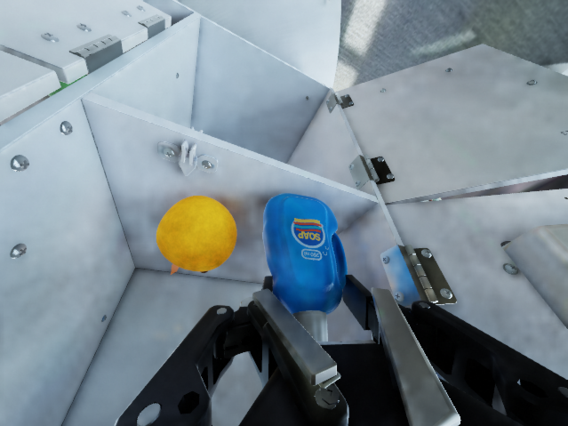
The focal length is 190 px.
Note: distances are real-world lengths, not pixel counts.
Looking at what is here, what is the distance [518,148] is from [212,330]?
1.028 feet

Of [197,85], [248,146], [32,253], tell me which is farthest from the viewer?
[248,146]

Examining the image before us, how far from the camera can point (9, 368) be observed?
4.53 inches

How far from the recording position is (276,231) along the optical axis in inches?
5.82

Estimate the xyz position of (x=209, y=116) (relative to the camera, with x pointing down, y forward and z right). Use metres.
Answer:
(-0.204, 0.410, -0.158)

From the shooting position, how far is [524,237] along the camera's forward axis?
0.149 meters

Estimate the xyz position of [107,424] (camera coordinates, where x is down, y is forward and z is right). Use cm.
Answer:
(23.3, 21.3, -19.5)

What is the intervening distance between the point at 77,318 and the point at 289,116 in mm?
433

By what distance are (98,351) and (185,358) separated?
28.7cm

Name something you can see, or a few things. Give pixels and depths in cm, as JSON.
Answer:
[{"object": "blue bottle", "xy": [311, 260], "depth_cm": 13.6}, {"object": "yellow ball toy", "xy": [189, 238], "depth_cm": 14.6}]

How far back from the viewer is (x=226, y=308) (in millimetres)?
100

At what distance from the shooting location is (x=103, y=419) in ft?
0.701

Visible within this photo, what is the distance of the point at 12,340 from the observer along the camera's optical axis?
11.2 centimetres

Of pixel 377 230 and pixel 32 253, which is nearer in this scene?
pixel 32 253

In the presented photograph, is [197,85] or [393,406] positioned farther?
[197,85]

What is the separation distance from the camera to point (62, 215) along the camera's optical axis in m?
0.125

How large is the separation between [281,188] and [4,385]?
216mm

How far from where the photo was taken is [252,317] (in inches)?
3.75
